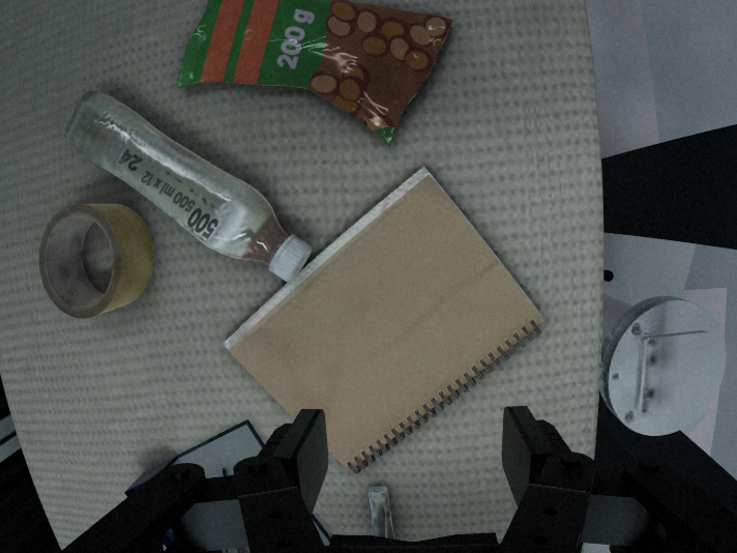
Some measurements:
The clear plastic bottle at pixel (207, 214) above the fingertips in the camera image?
Yes.
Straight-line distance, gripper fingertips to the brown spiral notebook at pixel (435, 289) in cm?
Roughly 21.5 centimetres.
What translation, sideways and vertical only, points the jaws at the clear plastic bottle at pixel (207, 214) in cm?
14.3 centimetres left; 7.9 centimetres up.
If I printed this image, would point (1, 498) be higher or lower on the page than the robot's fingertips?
Lower.
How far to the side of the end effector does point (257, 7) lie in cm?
11.7 centimetres left.
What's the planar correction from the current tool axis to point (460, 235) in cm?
3.3 centimetres right; 6.0 centimetres up.
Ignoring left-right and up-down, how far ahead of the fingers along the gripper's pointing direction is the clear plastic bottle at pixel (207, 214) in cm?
Roughly 17.6 centimetres.
